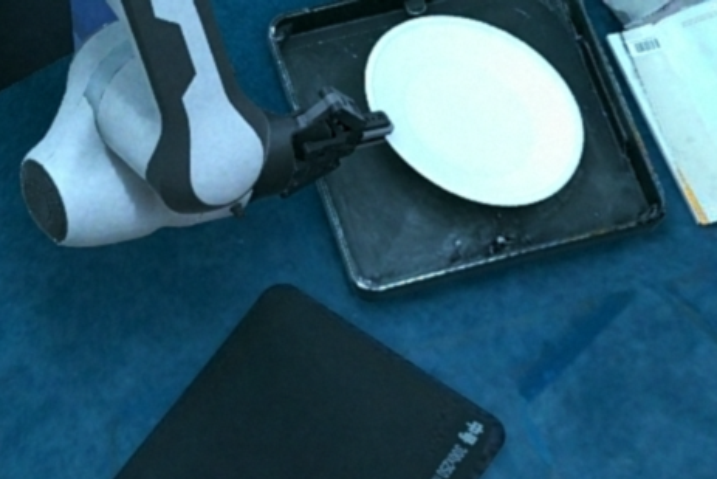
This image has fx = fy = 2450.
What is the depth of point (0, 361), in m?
2.071
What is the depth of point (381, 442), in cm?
206.6
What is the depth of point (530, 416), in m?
2.090
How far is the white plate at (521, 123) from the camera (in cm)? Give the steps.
True size ≈ 20.7 cm
Edge pixels: (376, 44), (571, 174)
Size in the image = √((571 − 376)² + (174 − 44)²) = 234 px
Depth = focal length × true size ÷ size in the image = 2450 × 20.7 ÷ 234 = 216.7 cm
